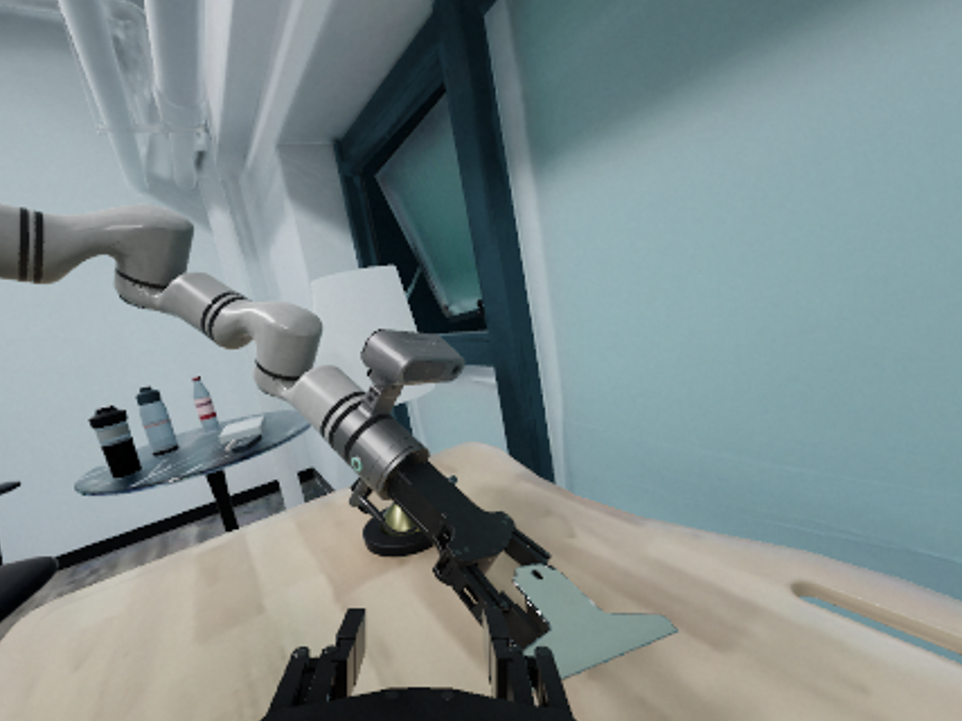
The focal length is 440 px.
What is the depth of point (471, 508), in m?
0.346
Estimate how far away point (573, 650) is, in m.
0.256
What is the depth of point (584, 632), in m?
0.273
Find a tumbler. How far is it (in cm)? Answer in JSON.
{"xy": [120, 449], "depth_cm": 138.6}
